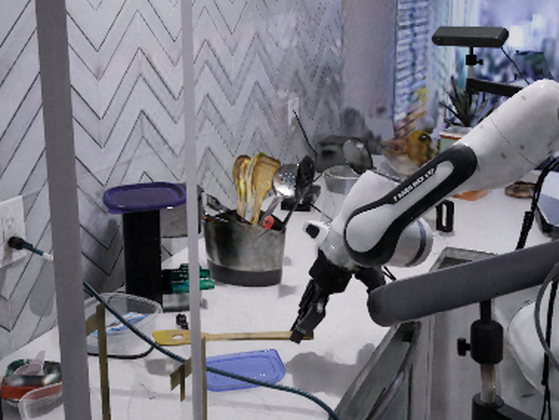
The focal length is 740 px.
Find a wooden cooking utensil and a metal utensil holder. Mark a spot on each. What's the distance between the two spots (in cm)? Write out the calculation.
Wooden cooking utensil: pixel (225, 337), depth ~ 135.9 cm
Metal utensil holder: pixel (259, 258), depth ~ 170.4 cm
Offset in the image plane ~ 10.2 cm
Depth offset = 170.4 - 135.9 = 34.5 cm
Total distance = sqrt(offset in the image plane**2 + depth offset**2) = sqrt(10.2**2 + 34.5**2) = 36.0 cm
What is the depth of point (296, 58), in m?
2.543
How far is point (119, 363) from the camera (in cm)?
138.5
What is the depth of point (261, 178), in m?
1.801
